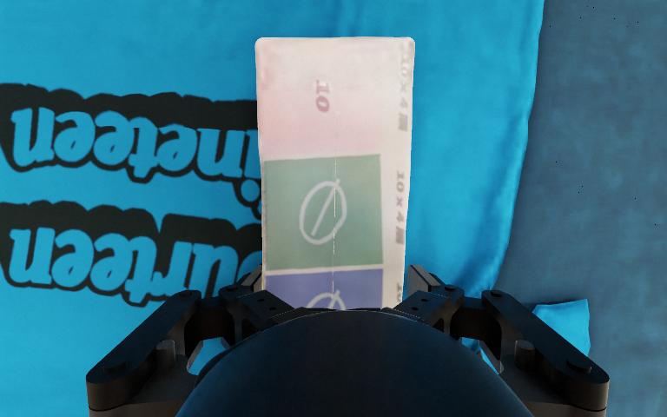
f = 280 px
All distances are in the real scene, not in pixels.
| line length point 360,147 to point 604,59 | 181 millimetres |
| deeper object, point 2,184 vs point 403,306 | Point 2,184 |
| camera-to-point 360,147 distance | 130 millimetres |
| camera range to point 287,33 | 170 millimetres |
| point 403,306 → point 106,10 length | 237 millimetres |
